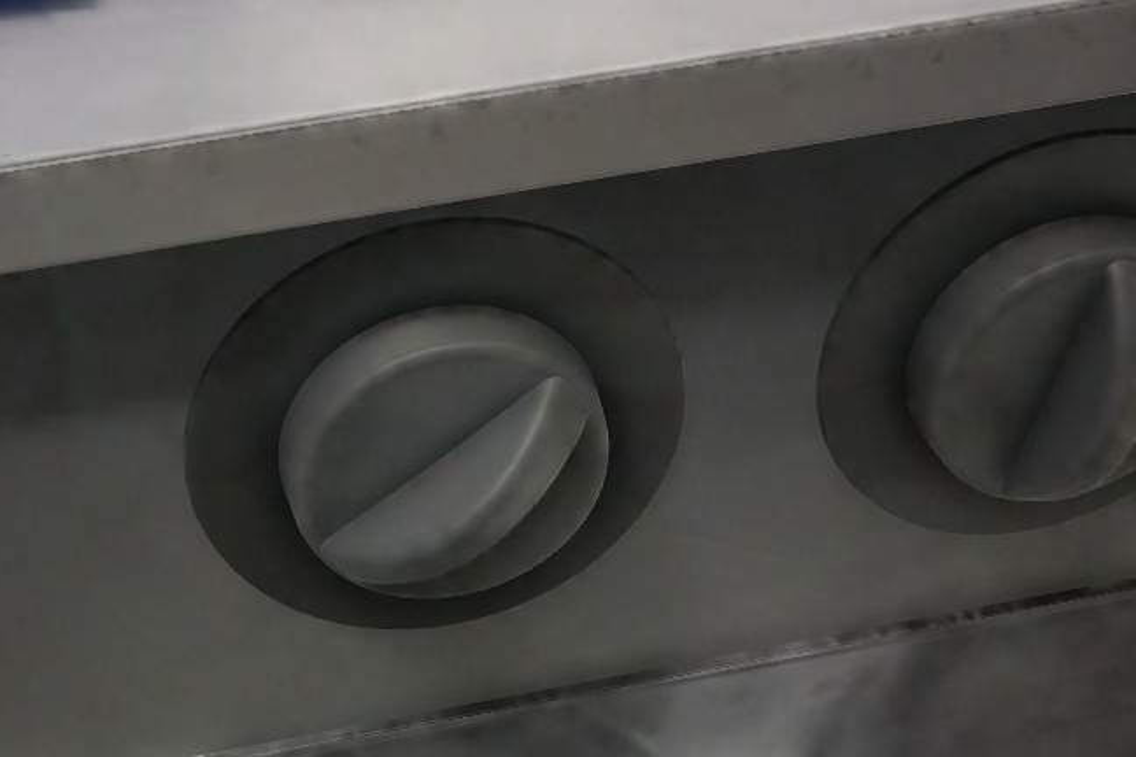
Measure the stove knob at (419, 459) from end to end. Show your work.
True size: about 3.6 cm
Endpoints: (289, 503), (599, 400)
Apparent size = sqrt((599 - 289)^2 + (503 - 400)^2) = 327 px
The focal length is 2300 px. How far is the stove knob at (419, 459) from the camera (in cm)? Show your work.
Depth = focal length * true size / apparent size = 2300 * 3.6 / 327 = 25.3 cm
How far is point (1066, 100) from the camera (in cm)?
24.8
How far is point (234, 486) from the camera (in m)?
0.262
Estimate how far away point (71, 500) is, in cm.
26.0
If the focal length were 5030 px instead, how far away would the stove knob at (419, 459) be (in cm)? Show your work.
Depth = focal length * true size / apparent size = 5030 * 3.6 / 327 = 55.4 cm
